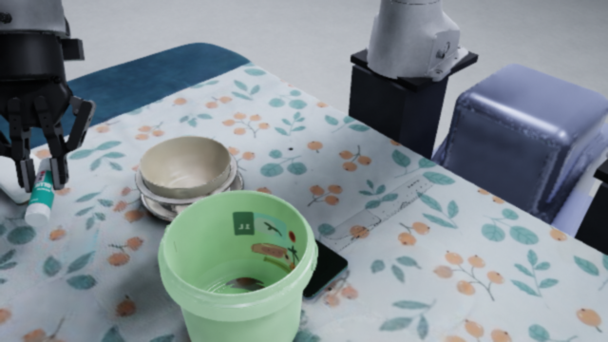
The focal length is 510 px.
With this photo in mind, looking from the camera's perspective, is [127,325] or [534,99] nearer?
[127,325]

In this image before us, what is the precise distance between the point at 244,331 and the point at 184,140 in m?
0.331

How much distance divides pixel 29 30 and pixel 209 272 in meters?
0.319

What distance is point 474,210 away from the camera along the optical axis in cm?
68.8

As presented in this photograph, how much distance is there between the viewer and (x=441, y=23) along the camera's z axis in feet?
3.108

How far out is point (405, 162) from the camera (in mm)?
767

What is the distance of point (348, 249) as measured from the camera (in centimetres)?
62.9

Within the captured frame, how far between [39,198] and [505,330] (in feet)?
1.725

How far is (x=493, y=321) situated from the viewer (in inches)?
21.65

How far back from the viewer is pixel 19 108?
0.553 metres

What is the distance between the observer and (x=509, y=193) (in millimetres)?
897

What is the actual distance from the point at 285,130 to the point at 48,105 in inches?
14.50

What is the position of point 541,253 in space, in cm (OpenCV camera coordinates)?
(29.5, 10.2, 62.9)

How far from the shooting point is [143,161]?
66.4 cm

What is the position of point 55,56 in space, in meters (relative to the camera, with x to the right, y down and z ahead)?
(-0.272, -0.125, 0.556)

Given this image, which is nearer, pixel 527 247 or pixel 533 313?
pixel 533 313

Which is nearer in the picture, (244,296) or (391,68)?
(244,296)
